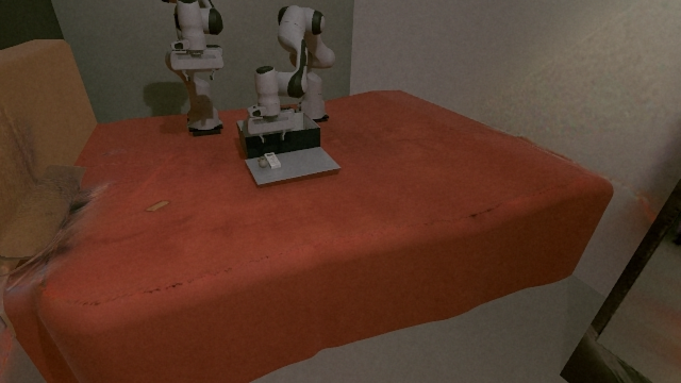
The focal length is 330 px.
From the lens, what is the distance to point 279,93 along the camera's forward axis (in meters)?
1.348

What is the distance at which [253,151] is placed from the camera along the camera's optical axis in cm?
145.3

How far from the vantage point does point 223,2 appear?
8.657 feet

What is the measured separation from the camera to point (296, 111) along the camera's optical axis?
6.786 feet

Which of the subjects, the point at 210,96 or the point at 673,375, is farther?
the point at 210,96

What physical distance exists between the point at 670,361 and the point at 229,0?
3.195 meters

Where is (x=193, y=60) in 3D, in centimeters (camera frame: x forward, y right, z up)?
(132.6, -59.4, 53.0)

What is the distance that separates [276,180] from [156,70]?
2077 mm

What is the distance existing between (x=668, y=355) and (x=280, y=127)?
55.63 inches

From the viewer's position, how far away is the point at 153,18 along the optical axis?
2504 millimetres

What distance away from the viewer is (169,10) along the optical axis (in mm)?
2519

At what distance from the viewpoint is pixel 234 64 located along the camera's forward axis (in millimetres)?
2880

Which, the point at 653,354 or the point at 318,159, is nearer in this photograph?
the point at 653,354

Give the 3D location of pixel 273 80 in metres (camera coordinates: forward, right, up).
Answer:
(1.266, -0.256, 0.428)

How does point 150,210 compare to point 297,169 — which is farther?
point 297,169

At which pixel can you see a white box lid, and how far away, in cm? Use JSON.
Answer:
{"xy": [291, 170], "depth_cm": 135.6}

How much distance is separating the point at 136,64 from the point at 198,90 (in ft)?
4.558

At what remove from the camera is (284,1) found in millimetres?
2812
